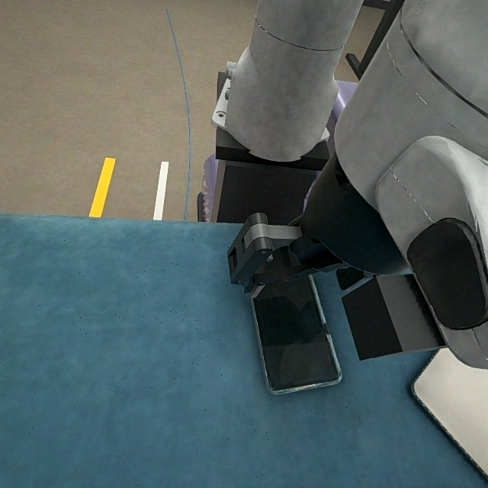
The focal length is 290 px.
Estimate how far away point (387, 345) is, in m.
0.096
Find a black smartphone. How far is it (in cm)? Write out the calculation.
Position in the image: (301, 320)
Edges: (257, 340), (328, 327)
Apparent size = sqrt((328 - 257)**2 + (340 - 327)**2) = 72 px
Actual size ~ 7.5 cm
Distance = focal length * actual size / apparent size = 290 * 7.5 / 72 = 30.2 cm
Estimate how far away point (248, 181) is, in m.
0.447
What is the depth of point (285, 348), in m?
0.278
